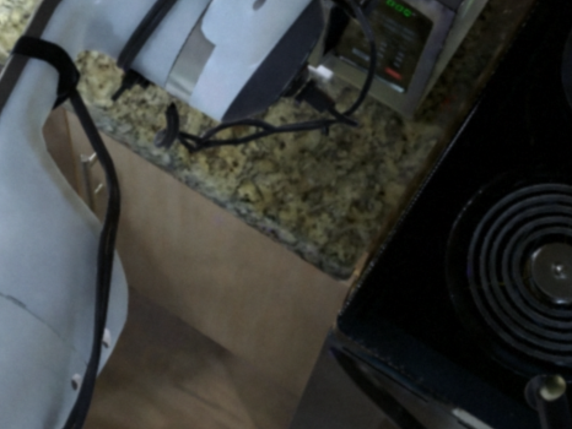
What is the distance between the camera and the surface at x=371, y=242, in feet? Just the number.
=> 5.2
closer one? the surface at x=286, y=281 / the surface at x=271, y=12
=> surface at x=271, y=12
Could you estimate how far the surface at x=491, y=140 is from the camera, in feet? Just the number.
=> 5.0
Pick the nearer of the surface at x=129, y=141 and the surface at x=221, y=422.
=> surface at x=129, y=141
